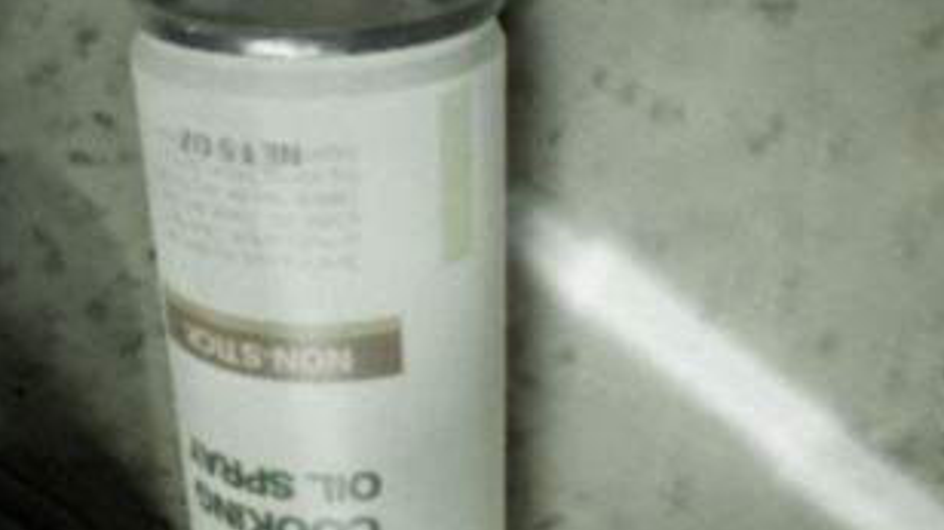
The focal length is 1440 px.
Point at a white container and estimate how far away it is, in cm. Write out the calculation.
Position in the image: (357, 470)
Edge pixels: (175, 407), (505, 407)
Size in pixels = 505 - 175 = 330 px
True size ≈ 5.0 cm
Distance from the camera = focal length × true size / size in pixels = 1440 × 5.0 / 330 = 21.8 cm
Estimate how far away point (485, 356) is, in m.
0.214
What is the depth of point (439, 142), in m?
0.190
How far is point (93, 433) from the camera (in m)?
0.280
